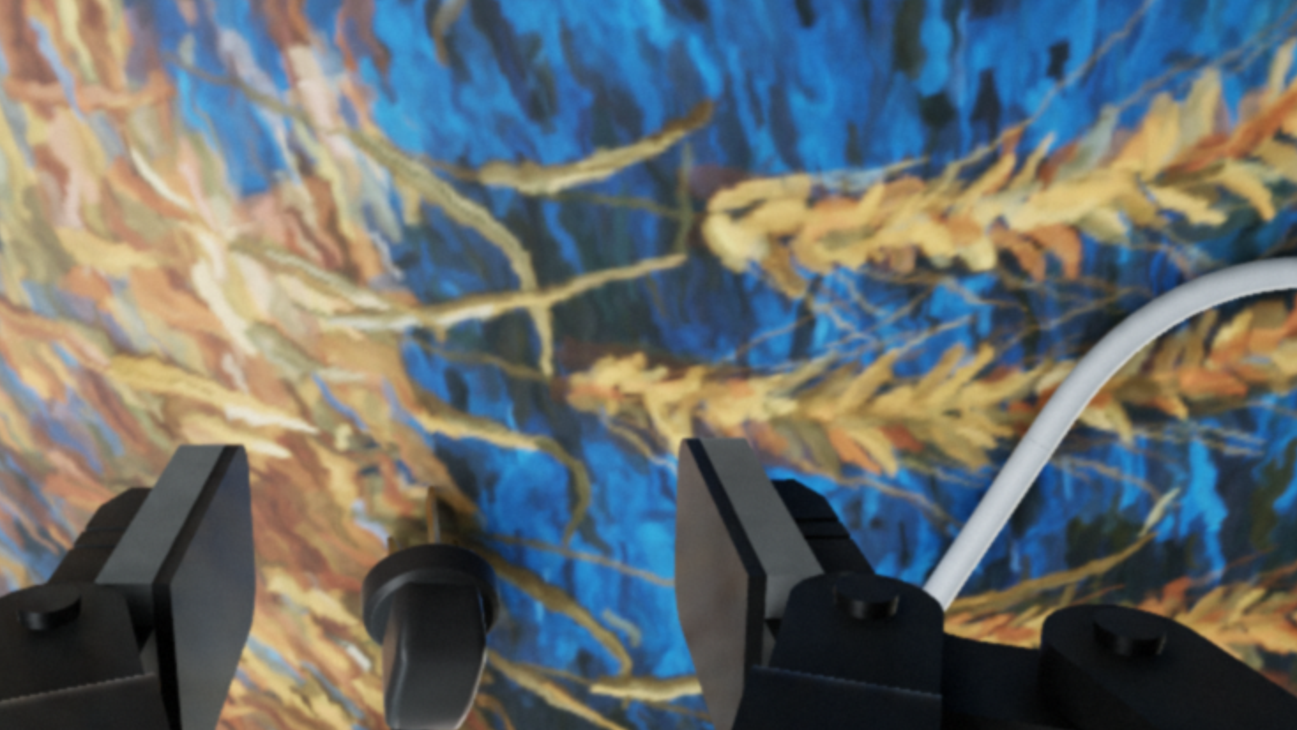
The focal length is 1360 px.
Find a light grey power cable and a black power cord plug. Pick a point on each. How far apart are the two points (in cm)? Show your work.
Light grey power cable: pixel (1110, 345), depth ≈ 30.7 cm
Black power cord plug: pixel (455, 614), depth ≈ 30.3 cm
Difference in the image plane ≈ 15.9 cm
Depth difference = 30.7 − 30.3 = 0.4 cm
Straight-line distance = √(difference in the image plane² + depth difference²) = √(15.9² + 0.4²) = 15.9 cm
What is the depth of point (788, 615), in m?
0.107
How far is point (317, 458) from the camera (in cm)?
32.8
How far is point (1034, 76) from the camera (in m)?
0.284
